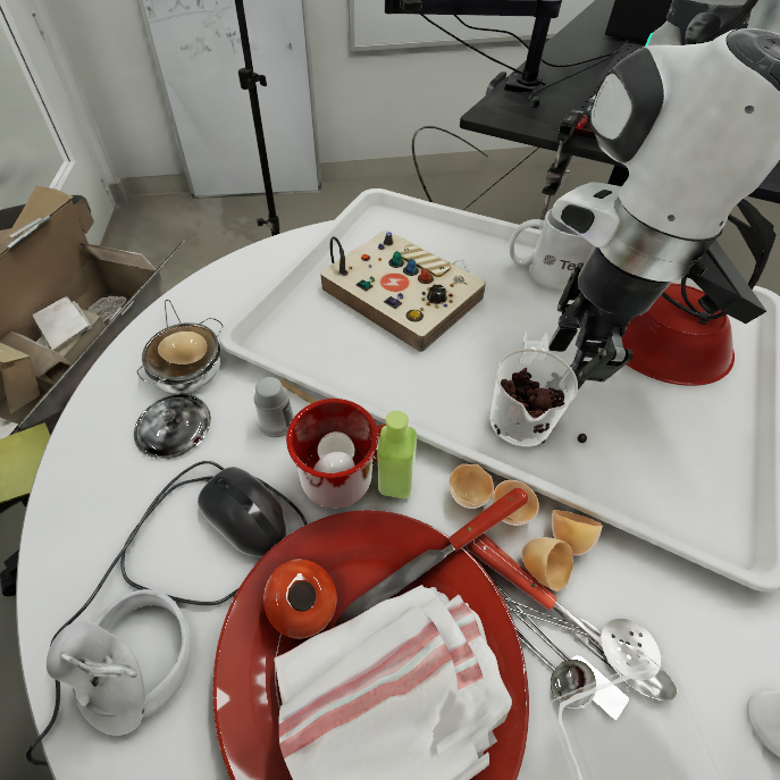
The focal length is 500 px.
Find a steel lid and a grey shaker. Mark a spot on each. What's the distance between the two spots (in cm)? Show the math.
Steel lid: at (158, 438), depth ≈ 58.9 cm
Grey shaker: at (267, 408), depth ≈ 56.1 cm
Difference across the image ≈ 13.7 cm
Depth difference = 58.9 − 56.1 = 2.8 cm
Distance = √(difference across the image² + depth difference²) = √(13.7² + 2.8²) = 14.0 cm
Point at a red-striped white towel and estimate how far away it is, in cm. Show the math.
Position in the image: (413, 711)
Edges: (282, 756), (498, 670)
Span in pixels = √((498 − 282)² + (756 − 670)²) = 232 px
Physical span ≈ 16.1 cm
Depth = focal length × physical span / span in pixels = 500 × 16.1 / 232 = 34.7 cm
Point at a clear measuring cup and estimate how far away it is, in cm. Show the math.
Position in the image: (561, 377)
Edges: (500, 431), (555, 354)
Span in pixels = √((555 − 500)² + (431 − 354)²) = 95 px
Physical span ≈ 10.4 cm
Depth = focal length × physical span / span in pixels = 500 × 10.4 / 95 = 54.7 cm
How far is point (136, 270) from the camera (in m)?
1.06
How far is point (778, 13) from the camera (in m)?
0.43
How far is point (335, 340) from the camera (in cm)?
69.6
